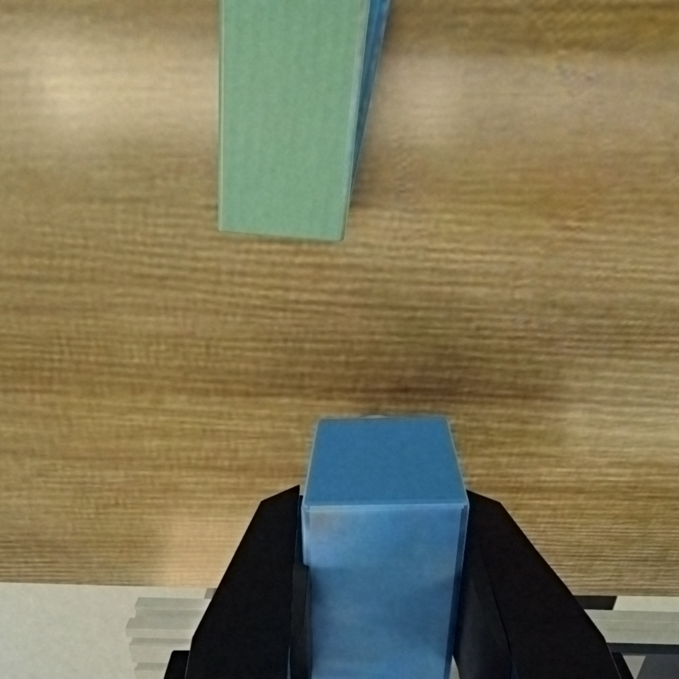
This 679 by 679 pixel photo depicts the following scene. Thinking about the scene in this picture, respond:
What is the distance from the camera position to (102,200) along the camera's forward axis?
179mm

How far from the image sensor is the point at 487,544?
101mm

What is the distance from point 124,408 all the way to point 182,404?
2.4 cm

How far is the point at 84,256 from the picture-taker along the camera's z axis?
0.187 meters

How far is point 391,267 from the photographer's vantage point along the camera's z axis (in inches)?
7.39

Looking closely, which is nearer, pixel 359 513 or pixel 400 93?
pixel 359 513

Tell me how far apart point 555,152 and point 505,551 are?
131 mm

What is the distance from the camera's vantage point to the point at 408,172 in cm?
17.4

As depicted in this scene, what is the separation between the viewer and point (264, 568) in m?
0.094

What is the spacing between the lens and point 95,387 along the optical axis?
0.209 meters

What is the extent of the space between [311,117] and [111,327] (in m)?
0.125

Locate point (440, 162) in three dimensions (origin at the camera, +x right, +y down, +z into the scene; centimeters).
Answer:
(3.3, -5.9, 17.3)

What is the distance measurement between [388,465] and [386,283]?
10.2 centimetres

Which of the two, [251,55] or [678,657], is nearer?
[251,55]

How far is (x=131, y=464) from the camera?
0.737ft

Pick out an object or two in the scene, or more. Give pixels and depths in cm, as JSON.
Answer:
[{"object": "green block", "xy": [319, 63], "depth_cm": 10.8}, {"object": "blue rectangular block", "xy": [369, 484], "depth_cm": 9.4}]

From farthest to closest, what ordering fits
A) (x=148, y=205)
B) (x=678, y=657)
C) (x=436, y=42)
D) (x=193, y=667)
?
(x=678, y=657) → (x=148, y=205) → (x=436, y=42) → (x=193, y=667)

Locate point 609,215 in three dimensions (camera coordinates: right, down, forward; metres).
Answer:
(0.093, -0.042, 0.179)
